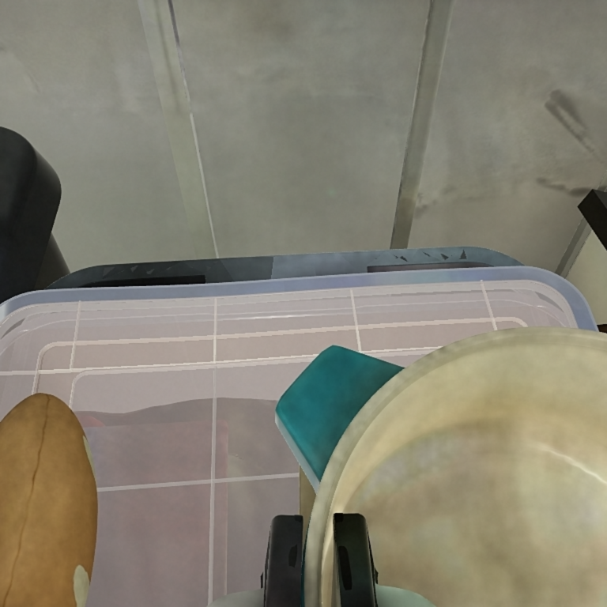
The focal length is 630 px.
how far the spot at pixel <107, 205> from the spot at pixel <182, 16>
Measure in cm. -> 46.7
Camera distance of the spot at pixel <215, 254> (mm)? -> 1488
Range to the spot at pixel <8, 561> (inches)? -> 9.9
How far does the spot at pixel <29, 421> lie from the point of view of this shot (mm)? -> 288
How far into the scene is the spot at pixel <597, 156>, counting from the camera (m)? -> 1.326
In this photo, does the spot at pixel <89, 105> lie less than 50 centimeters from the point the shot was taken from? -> no
